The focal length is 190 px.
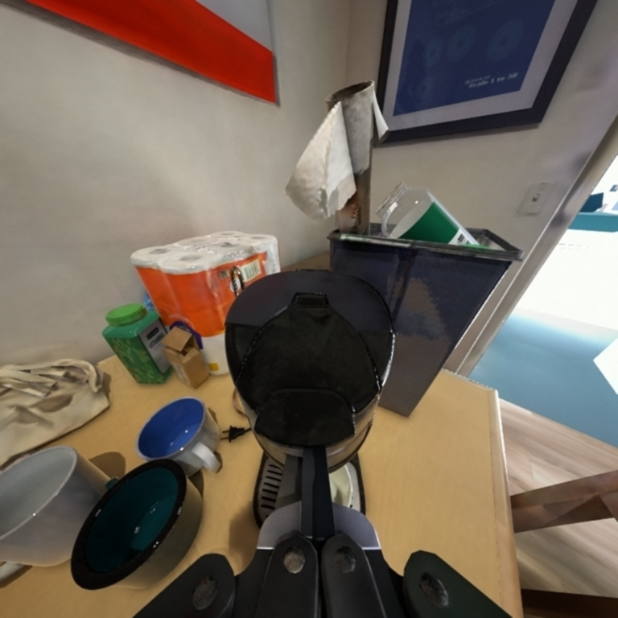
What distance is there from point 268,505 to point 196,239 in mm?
604

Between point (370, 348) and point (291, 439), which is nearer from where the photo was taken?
point (291, 439)

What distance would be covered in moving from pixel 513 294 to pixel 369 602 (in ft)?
4.335

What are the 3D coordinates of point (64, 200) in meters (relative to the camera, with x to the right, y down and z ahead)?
(-0.528, -0.234, 0.411)

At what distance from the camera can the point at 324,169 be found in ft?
0.559

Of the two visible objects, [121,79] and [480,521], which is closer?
[480,521]

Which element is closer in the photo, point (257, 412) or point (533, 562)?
point (257, 412)

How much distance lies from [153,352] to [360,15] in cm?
156.8

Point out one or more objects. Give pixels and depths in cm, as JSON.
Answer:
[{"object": "small cardboard box", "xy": [176, 348], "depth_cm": 41.1}, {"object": "coffee machine", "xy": [310, 364], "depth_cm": 12.5}, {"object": "dark green mug", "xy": [142, 537], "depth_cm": 26.4}, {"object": "paper towel tube", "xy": [334, 159], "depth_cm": 17.8}, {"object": "green vitamin bottle", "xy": [140, 359], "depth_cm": 42.7}]

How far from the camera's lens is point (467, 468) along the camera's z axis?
13.07 inches

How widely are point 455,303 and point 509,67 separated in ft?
3.558

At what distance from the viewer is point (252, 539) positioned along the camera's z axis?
0.867 ft

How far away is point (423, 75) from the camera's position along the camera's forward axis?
797 millimetres

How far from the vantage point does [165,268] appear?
1.145 feet

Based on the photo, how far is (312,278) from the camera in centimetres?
23.5

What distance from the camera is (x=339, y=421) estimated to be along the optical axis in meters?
0.098

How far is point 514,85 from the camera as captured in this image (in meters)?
0.683

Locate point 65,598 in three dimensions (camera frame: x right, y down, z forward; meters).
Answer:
(-0.290, 0.344, 0.226)
